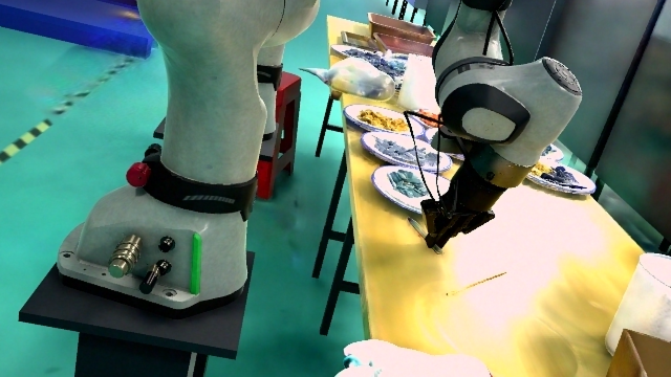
which of the surface at x=454, y=66 and the translucent plastic bag at pixel x=354, y=81 does the camera see from farther away
Format: JSON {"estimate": "translucent plastic bag at pixel x=354, y=81"}
I'd like to know the distance between the translucent plastic bag at pixel x=354, y=81 and the surface at x=454, y=66. Measure in centimetres. Roughly is fine. Format: JSON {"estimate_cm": 107}
What's the camera's distance to the surface at x=240, y=152, in centimetres? Roughly is fine. Format: JSON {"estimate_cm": 72}
